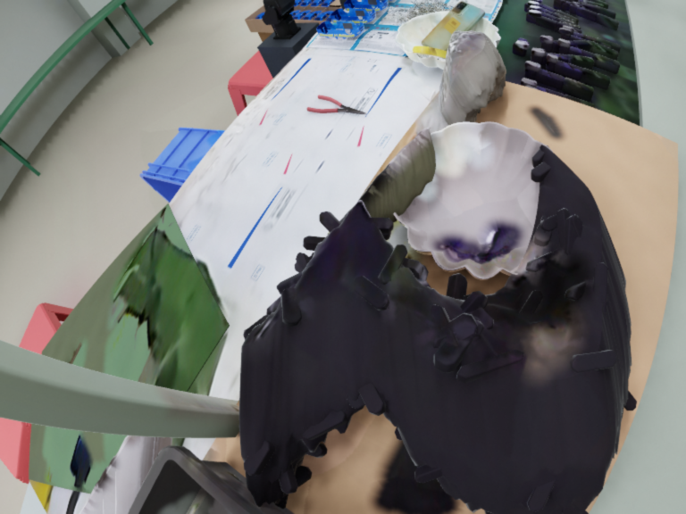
pixel (417, 430) or pixel (452, 194) in front = pixel (417, 430)
pixel (182, 448) observed depth = 12.2 inches
estimated 3D distance, pixel (540, 128) to pixel (502, 46) = 14.3 inches
line length pixel (194, 307) to pixel (182, 448) = 11.2 inches
